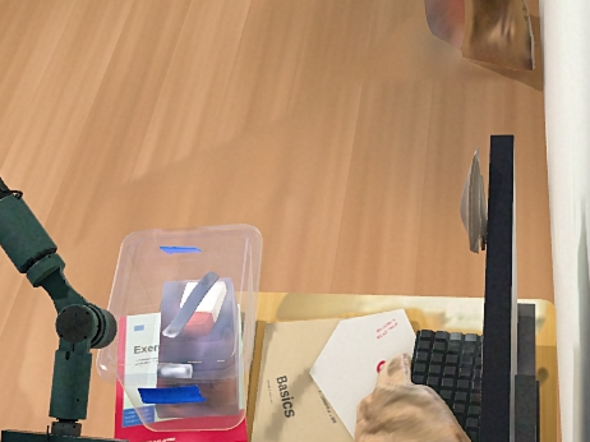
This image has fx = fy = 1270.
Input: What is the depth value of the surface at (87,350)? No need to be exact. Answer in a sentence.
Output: Measured from the camera, the surface at (87,350) is 1.6 m away.
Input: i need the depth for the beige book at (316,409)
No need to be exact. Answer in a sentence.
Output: The camera is separated from the beige book at (316,409) by 1.8 m.
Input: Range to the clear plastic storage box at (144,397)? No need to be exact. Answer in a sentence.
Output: The clear plastic storage box at (144,397) lies at roughly 1.7 m from the camera.
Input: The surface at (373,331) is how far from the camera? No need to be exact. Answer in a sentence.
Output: Measured from the camera, the surface at (373,331) is 1.9 m away.
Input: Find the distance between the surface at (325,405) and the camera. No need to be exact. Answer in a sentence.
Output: The camera's distance to the surface at (325,405) comes out to 1.8 m.
